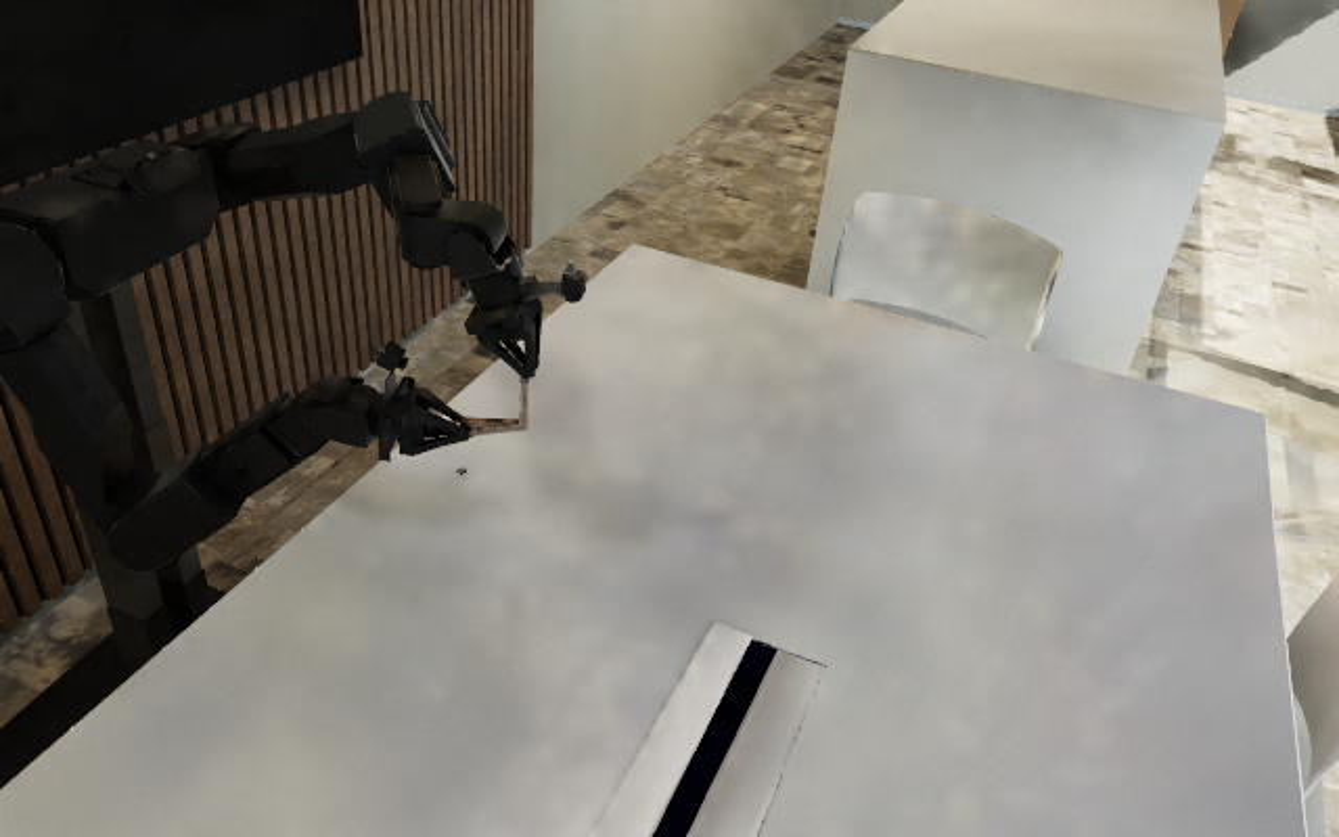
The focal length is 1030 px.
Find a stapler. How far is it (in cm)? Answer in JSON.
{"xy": [503, 427], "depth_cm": 128.1}
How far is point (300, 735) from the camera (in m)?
1.07
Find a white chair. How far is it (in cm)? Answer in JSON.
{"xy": [1001, 296], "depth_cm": 229.6}
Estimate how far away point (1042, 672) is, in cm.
123.0
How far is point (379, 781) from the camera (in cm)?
103.5
